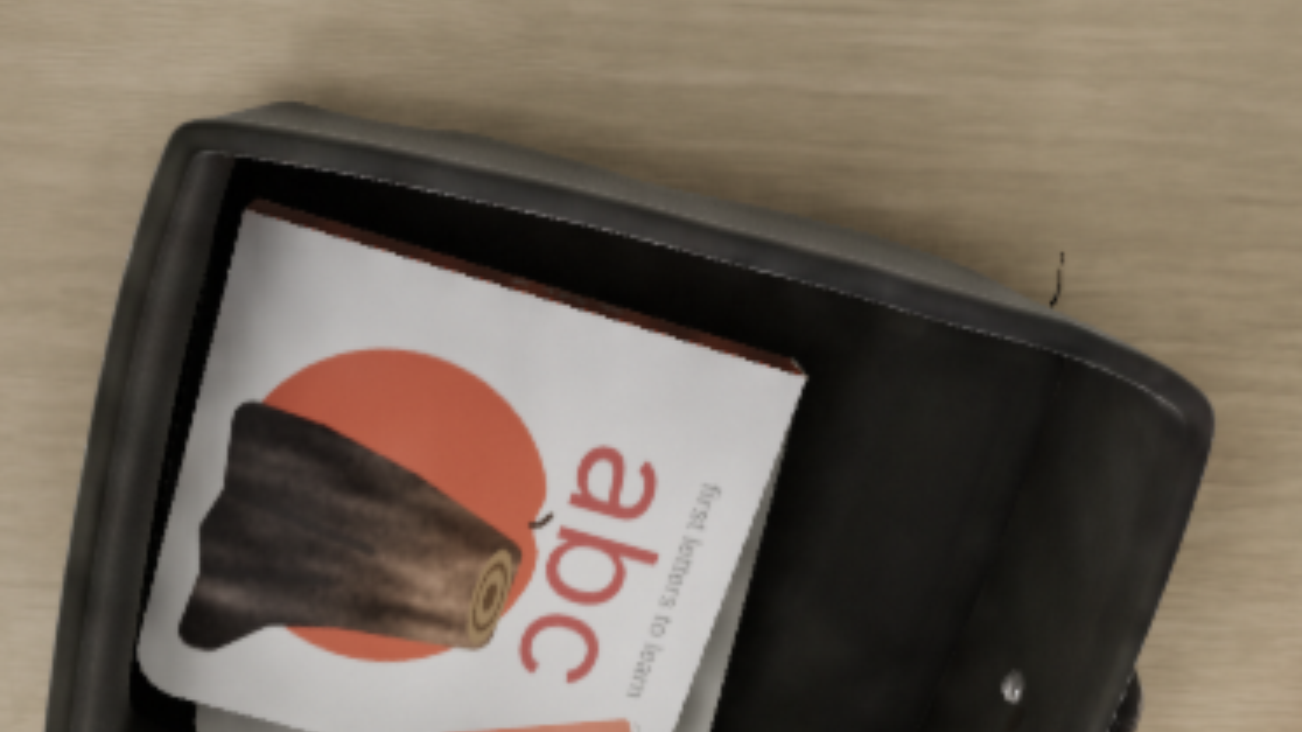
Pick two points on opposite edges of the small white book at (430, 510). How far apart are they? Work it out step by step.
Real size ~ 9.9 cm
Endpoints: (189, 438), (722, 598)
Size in the image = sqrt((722 - 189)**2 + (598 - 438)**2) = 556 px
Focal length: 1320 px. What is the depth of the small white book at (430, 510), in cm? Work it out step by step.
Distance = focal length * real size / size in the image = 1320 * 9.9 / 556 = 23.5 cm
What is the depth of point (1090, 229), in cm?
25.6
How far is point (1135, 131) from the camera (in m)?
0.251
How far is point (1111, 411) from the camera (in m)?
0.228
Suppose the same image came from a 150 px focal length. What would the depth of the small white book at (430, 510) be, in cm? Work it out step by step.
Distance = focal length * real size / size in the image = 150 * 9.9 / 556 = 2.7 cm
